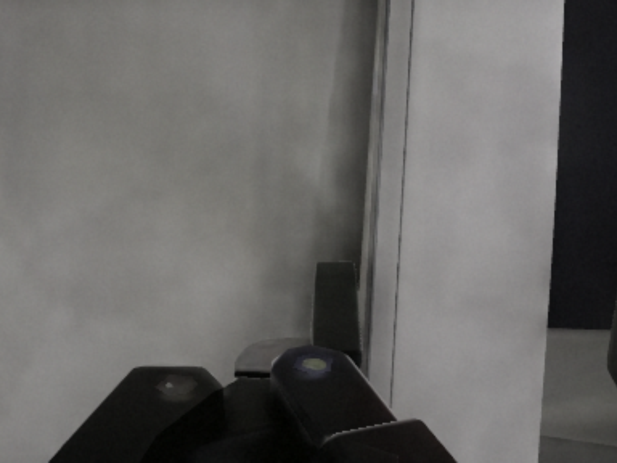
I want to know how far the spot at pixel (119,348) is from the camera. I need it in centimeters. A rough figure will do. Close to 19 centimeters.
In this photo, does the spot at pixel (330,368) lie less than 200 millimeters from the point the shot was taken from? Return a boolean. True
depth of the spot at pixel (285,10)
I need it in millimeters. About 161 millimeters from the camera.
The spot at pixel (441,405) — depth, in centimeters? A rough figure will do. That's 17 centimeters.
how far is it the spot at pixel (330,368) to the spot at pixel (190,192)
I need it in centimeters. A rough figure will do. Looks like 7 centimeters.
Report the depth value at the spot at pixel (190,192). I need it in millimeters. Approximately 177 millimeters.
